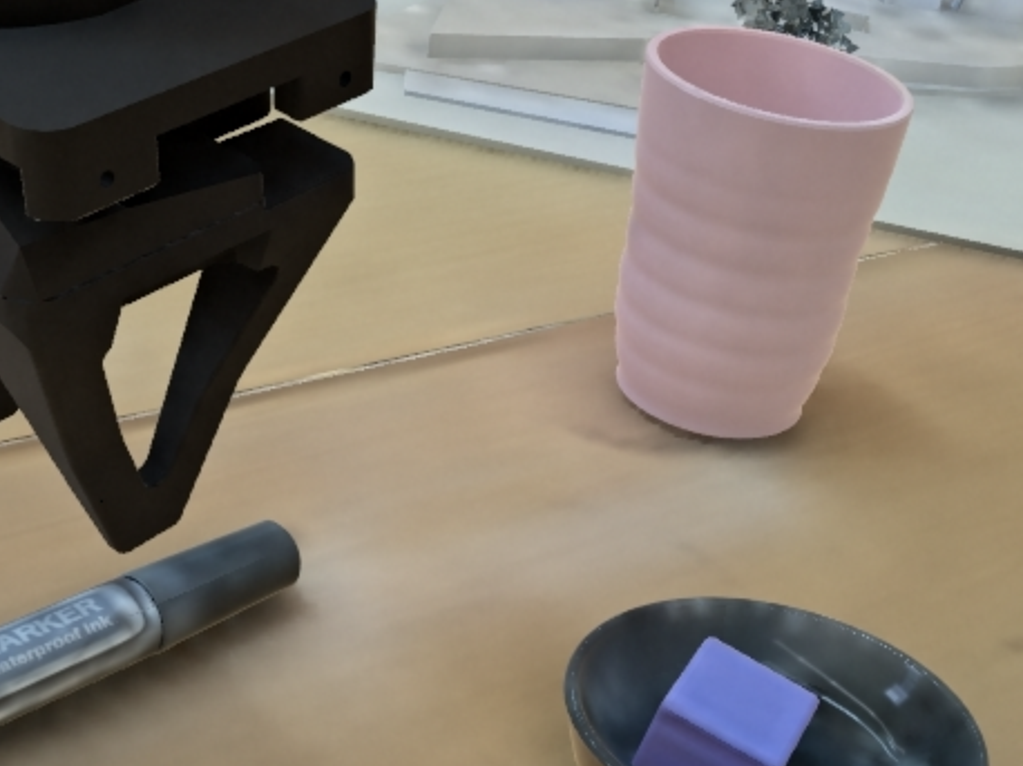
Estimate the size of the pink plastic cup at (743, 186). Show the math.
Actual size: about 12.2 cm
Edge pixels: (665, 421), (794, 36)
Apparent size = sqrt((794 - 665)^2 + (421 - 36)^2) = 406 px
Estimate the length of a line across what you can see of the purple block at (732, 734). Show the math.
Actual size: about 2.8 cm
Edge pixels: (665, 697), (786, 764)
Apparent size = sqrt((786 - 665)^2 + (764 - 697)^2) = 138 px
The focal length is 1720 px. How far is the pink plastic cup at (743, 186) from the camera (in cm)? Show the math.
Distance from the camera = focal length * actual size / apparent size = 1720 * 12.2 / 406 = 51.7 cm
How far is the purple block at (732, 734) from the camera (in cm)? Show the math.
Distance from the camera = focal length * actual size / apparent size = 1720 * 2.8 / 138 = 34.9 cm
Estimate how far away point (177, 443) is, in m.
0.302
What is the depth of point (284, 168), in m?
0.274
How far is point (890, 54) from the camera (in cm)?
81.7
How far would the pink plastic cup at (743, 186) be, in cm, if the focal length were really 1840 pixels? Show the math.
Distance from the camera = focal length * actual size / apparent size = 1840 * 12.2 / 406 = 55.3 cm
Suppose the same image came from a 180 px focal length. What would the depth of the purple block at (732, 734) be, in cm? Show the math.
Distance from the camera = focal length * actual size / apparent size = 180 * 2.8 / 138 = 3.7 cm
